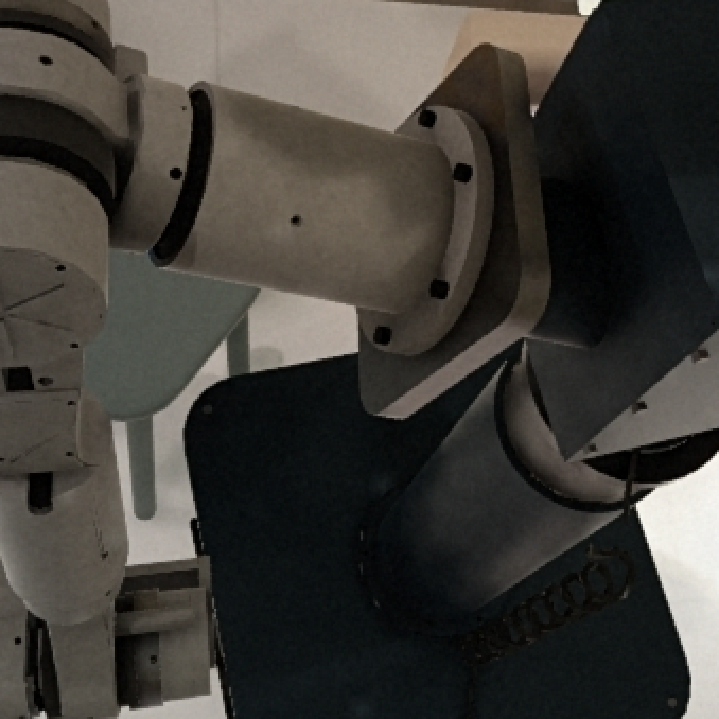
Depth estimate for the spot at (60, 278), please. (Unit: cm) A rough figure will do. From the look of it, the spot at (60, 278) is 44 cm from the camera.
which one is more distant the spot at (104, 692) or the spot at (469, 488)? Comparing the spot at (469, 488) and the spot at (104, 692), the more distant object is the spot at (469, 488).
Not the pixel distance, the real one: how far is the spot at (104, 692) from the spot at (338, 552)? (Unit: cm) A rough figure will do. The Euclidean distance from the spot at (104, 692) to the spot at (338, 552) measures 78 cm.
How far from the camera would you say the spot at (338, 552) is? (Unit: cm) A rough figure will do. In this image, the depth of the spot at (338, 552) is roughly 150 cm.
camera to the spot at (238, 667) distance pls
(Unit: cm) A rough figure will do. From where the picture was taken, the spot at (238, 667) is about 144 cm away.
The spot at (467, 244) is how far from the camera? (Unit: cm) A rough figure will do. The spot at (467, 244) appears at a camera distance of 53 cm.
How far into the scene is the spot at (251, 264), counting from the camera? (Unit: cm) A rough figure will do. The estimated depth of the spot at (251, 264) from the camera is 52 cm.
